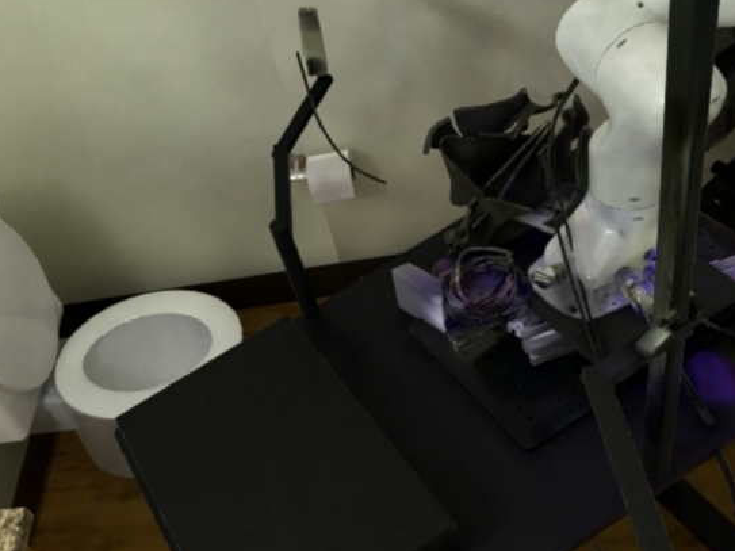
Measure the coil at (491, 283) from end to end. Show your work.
Actual size ≈ 12.2 cm
Opposite edges: (445, 298), (523, 274)
Size in pixels = √((523 − 445)² + (298 − 274)²) = 82 px
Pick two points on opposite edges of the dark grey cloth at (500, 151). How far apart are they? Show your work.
Actual size ≈ 22.5 cm
Opposite edges: (490, 103), (518, 236)
Size in pixels = √((518 − 490)² + (236 − 103)²) = 136 px
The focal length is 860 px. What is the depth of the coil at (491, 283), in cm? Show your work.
Distance from the camera = focal length × actual size ÷ size in pixels = 860 × 12.2 ÷ 82 = 128.0 cm
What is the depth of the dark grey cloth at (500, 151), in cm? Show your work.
Distance from the camera = focal length × actual size ÷ size in pixels = 860 × 22.5 ÷ 136 = 142.3 cm
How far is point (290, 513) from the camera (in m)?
1.15
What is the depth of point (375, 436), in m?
1.19
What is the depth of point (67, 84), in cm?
200.9
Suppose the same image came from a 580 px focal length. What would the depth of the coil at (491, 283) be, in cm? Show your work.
Distance from the camera = focal length × actual size ÷ size in pixels = 580 × 12.2 ÷ 82 = 86.3 cm
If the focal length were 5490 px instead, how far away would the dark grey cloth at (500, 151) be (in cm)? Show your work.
Distance from the camera = focal length × actual size ÷ size in pixels = 5490 × 22.5 ÷ 136 = 908.3 cm
